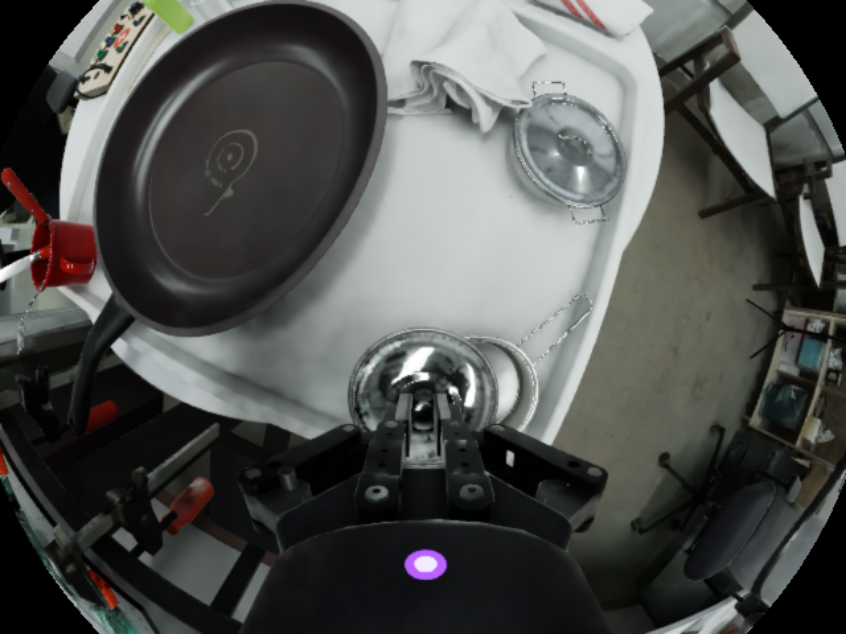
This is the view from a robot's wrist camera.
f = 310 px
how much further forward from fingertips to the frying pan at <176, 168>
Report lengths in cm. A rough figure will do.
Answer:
7cm forward.
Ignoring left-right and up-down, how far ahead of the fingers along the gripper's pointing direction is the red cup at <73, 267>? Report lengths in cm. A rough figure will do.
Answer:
2cm in the pointing direction.
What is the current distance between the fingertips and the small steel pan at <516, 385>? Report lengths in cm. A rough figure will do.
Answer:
11cm, roughly.
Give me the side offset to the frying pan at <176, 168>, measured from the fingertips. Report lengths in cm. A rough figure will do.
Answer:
Just about 25cm left.
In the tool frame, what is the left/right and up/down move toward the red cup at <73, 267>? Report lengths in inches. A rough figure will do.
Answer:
It's 15in left and 4in up.
